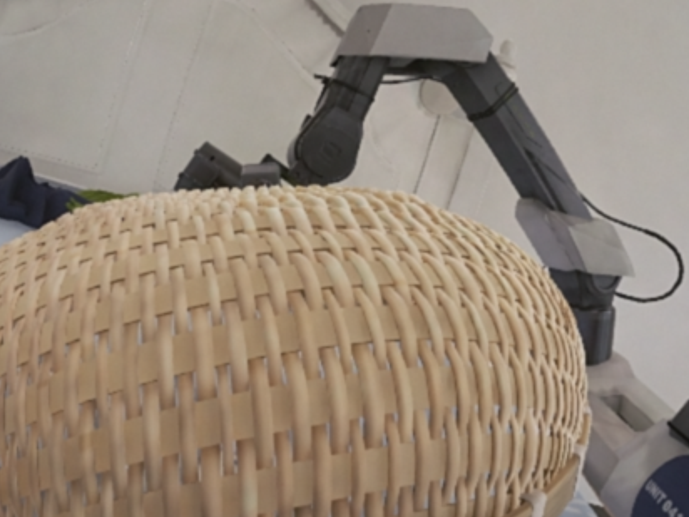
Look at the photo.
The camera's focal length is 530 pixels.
how far away is the dark blue garment at <7, 194> from the camera in this shot
Use a full sentence.
Answer: The depth at the dark blue garment at <7, 194> is 56.7 centimetres.
Which is the more distant of the spot at pixel <428, 295> and the spot at pixel <457, 146>? Use a full sentence.
Answer: Given the spot at pixel <428, 295> and the spot at pixel <457, 146>, the farther one from the lens is the spot at pixel <457, 146>.
Estimate the camera's range to the woven basket at <377, 278>. Use a full sentence.
Answer: The woven basket at <377, 278> lies at roughly 11.1 centimetres from the camera.
I'd like to know which is nearer the camera: the spot at pixel <25, 251> or the spot at pixel <472, 79>. Use a full sentence.
Answer: Of the two, the spot at pixel <25, 251> and the spot at pixel <472, 79>, the one nearest the camera is the spot at pixel <25, 251>.
What's the depth of the spot at pixel <258, 328> in this frame? Use a full sentence.
Answer: From the lens, the spot at pixel <258, 328> is about 9.4 centimetres away.
depth from camera for the spot at pixel <676, 241>
Use a full sentence.
Answer: The spot at pixel <676, 241> appears at a camera distance of 117.2 centimetres.
Tell me the distance between the camera and the spot at pixel <99, 76>. Use a full sentence.
Answer: The depth of the spot at pixel <99, 76> is 105.8 centimetres.
How far is the woven basket at <377, 278> away from the dark blue garment at <7, 194>? Use a full sentence.
Answer: The direct distance between the woven basket at <377, 278> and the dark blue garment at <7, 194> works out to 63.3 centimetres.
